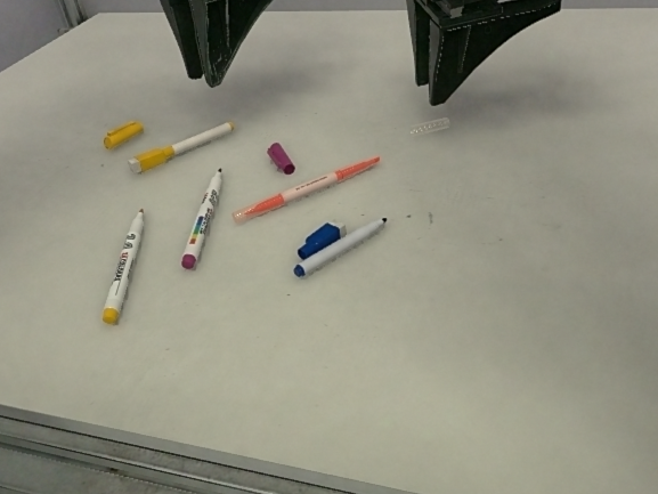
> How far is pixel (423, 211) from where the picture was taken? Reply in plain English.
Roughly 51.8 cm.
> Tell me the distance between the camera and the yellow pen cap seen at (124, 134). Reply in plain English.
Around 67.2 cm.
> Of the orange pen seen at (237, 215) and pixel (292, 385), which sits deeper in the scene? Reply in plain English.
The orange pen seen at (237, 215), I'd say.
